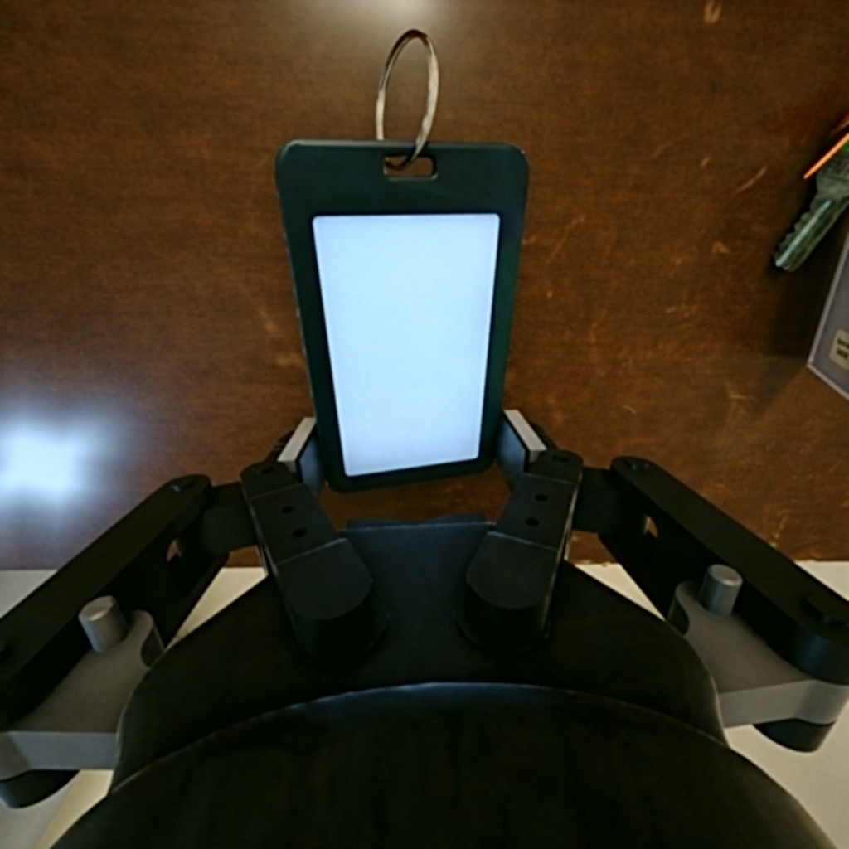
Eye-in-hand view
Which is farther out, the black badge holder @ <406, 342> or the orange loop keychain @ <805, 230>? The orange loop keychain.
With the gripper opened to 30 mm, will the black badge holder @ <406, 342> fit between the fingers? No.
